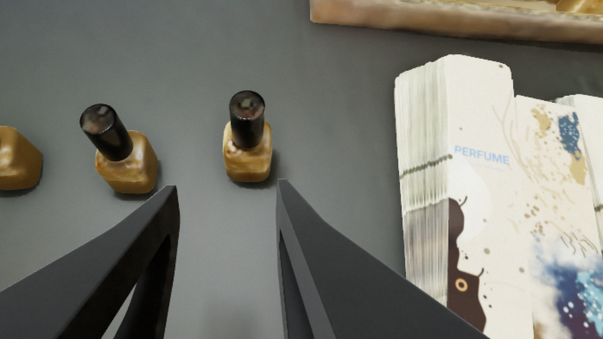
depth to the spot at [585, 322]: 19 cm
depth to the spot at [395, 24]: 27 cm
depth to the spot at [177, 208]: 12 cm
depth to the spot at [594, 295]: 20 cm
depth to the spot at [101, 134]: 16 cm
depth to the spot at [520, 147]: 22 cm
